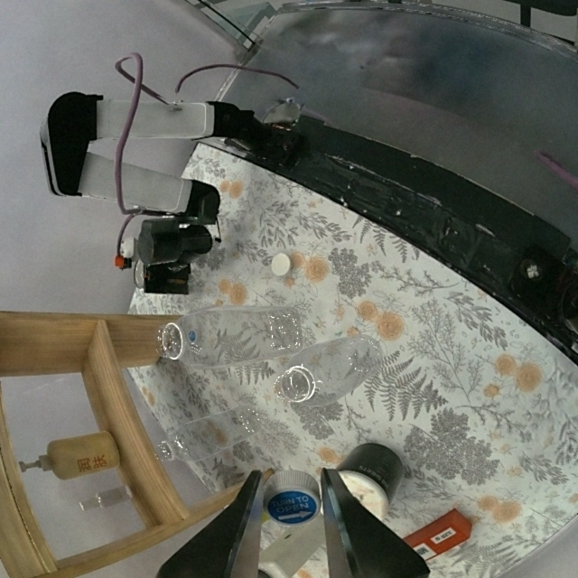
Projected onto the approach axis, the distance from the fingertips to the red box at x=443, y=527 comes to 146 mm.
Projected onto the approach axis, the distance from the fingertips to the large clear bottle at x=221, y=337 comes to 183 mm.
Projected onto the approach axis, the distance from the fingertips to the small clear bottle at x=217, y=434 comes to 275 mm.
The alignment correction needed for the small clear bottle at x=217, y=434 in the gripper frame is 114 mm left and 114 mm down.
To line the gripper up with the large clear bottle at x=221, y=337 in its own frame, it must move 58 mm up.
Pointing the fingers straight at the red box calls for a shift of 220 mm right and 231 mm down.
